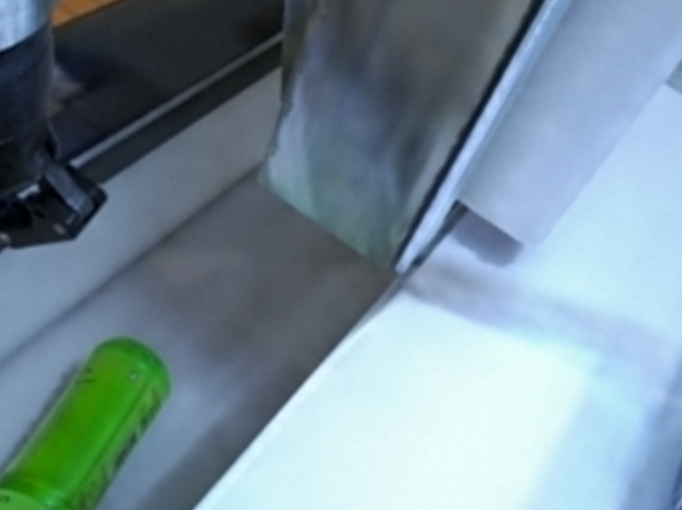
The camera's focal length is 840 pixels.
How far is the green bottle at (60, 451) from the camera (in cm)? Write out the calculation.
Actual size ≈ 6.2 cm
Edge pixels: (34, 432), (109, 487)
Apparent size = √((109 - 34)² + (487 - 432)²) = 93 px
Distance = focal length · actual size / apparent size = 840 · 6.2 / 93 = 56.0 cm
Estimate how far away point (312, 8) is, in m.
0.474
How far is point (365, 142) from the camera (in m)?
0.494
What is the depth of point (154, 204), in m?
0.701
